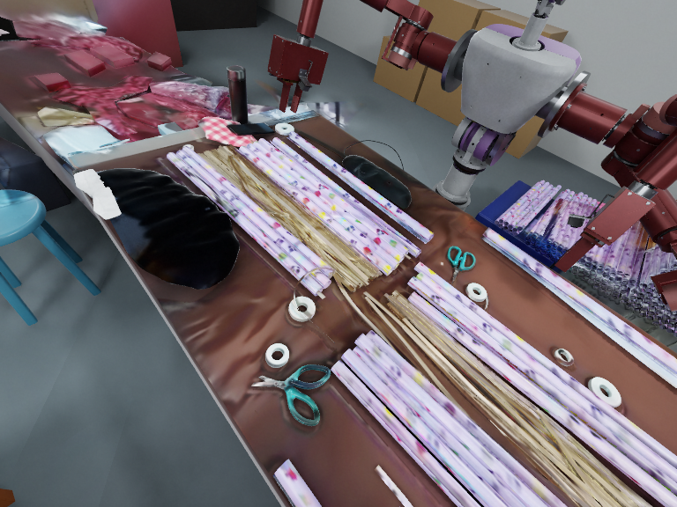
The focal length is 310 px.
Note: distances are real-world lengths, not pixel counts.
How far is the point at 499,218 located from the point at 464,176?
81.0 cm

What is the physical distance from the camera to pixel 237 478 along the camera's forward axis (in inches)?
43.83

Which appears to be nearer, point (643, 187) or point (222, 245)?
point (643, 187)

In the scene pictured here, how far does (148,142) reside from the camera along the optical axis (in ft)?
3.539

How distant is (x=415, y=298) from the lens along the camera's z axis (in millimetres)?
780

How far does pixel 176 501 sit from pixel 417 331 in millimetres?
1038

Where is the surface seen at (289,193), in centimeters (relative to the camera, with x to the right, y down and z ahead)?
(-15.8, -19.5, 99.4)

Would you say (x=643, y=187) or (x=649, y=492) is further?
(x=649, y=492)

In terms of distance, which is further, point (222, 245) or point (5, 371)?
point (5, 371)

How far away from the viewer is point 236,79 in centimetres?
111.8

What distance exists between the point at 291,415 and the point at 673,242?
34.98 inches

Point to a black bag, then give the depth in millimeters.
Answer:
[147,224], 772 millimeters

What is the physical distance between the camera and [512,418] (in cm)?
64.1

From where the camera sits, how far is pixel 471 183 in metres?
1.165

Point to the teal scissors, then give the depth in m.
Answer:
(454, 265), 0.905 m

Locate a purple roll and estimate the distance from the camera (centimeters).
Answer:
(314, 260), 80.8 centimeters

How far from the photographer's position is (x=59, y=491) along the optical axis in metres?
1.017

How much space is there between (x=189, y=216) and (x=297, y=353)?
453 mm

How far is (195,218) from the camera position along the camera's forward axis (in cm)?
80.0

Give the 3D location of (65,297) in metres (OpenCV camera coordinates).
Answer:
(-1.287, 0.210, 1.449)
